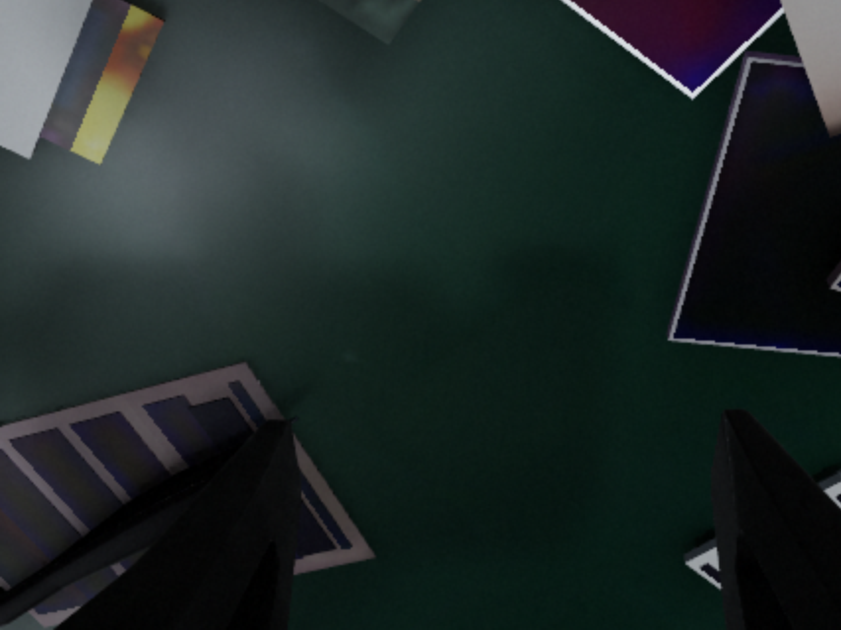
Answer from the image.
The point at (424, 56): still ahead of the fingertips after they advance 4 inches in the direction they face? No.
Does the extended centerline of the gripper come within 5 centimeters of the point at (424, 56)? Yes.
